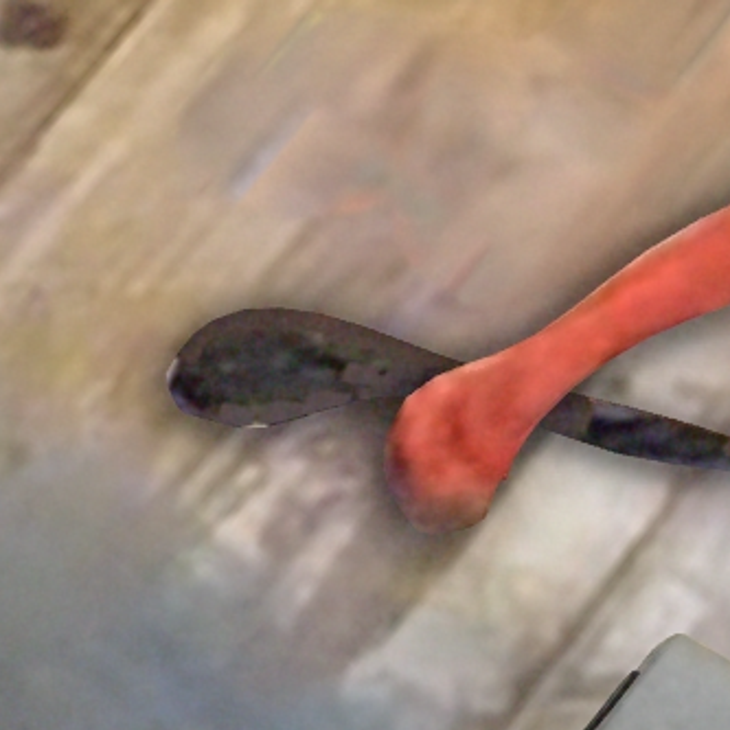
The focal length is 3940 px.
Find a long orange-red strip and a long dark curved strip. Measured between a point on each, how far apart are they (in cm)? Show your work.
Long orange-red strip: pixel (476, 448), depth ≈ 91.3 cm
Long dark curved strip: pixel (325, 371), depth ≈ 92.3 cm
Gap across the image ≈ 3.9 cm
Depth gap = 92.3 − 91.3 = 1.0 cm
Straight-line distance = √(gap across the image² + depth gap²) = √(3.9² + 1.0²) = 4.0 cm
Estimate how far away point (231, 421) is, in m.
0.920
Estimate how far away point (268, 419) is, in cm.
92.1
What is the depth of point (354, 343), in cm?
92.6
